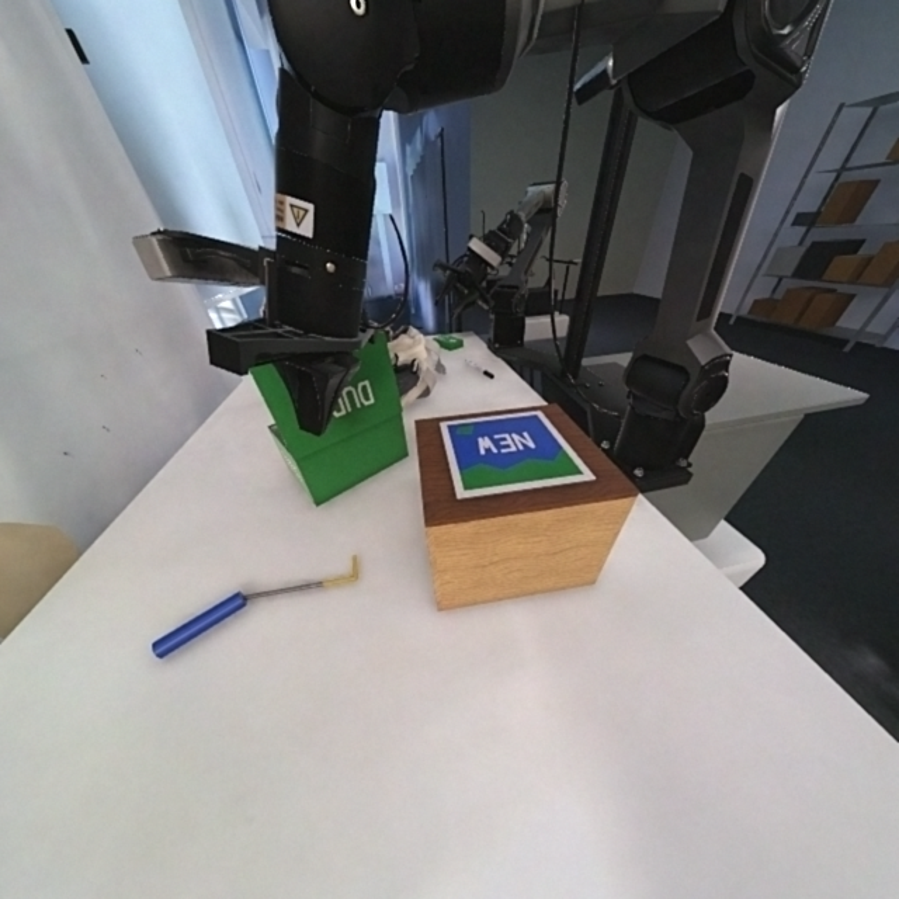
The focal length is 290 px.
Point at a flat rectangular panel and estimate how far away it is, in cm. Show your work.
Pixel: (469, 448)
Endpoints: (448, 461), (567, 444)
Span in the image = √((567 - 448)² + (461 - 444)²) = 120 px
True span ≈ 11.4 cm
Depth = focal length · true span / span in the image = 290 · 11.4 / 120 = 27.6 cm
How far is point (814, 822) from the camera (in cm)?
18.3
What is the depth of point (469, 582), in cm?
27.0
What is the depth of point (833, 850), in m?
0.17
